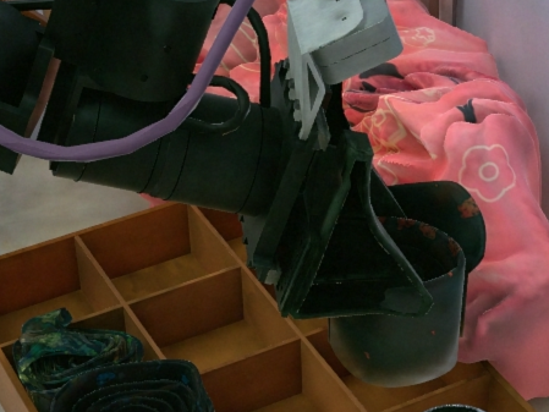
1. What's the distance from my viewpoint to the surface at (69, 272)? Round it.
Depth: 112 cm.
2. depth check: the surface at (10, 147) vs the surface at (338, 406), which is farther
My answer is the surface at (338, 406).
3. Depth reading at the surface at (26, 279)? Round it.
Close to 111 cm.
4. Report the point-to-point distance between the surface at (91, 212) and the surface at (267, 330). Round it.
roughly 21 cm
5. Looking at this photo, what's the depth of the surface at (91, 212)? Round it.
121 cm or so.
